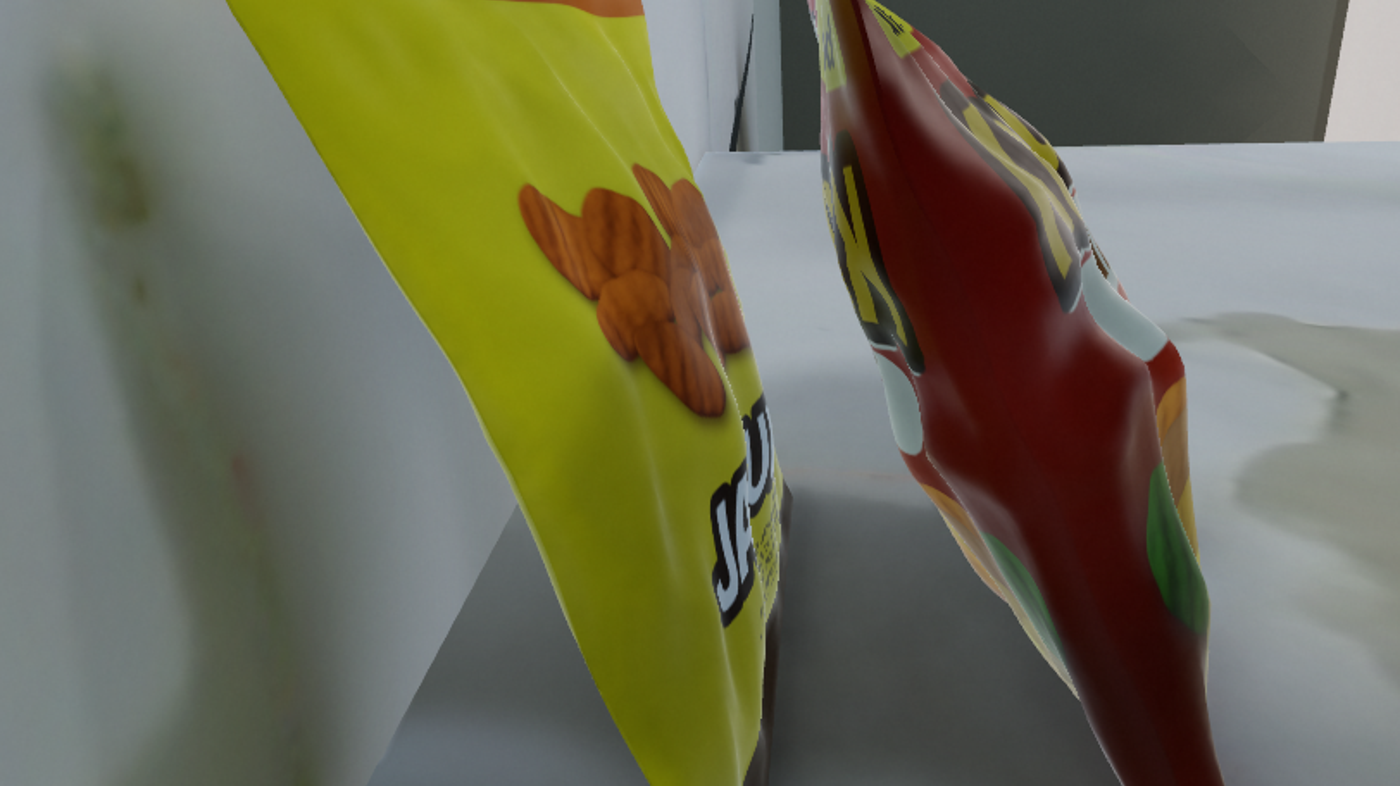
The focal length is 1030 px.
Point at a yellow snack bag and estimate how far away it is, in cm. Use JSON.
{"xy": [483, 192], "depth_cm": 12.9}
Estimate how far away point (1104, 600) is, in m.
0.114
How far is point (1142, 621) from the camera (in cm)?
11.6
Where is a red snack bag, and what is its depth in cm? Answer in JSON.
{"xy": [1047, 321], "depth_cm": 10.5}
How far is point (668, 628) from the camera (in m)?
0.140
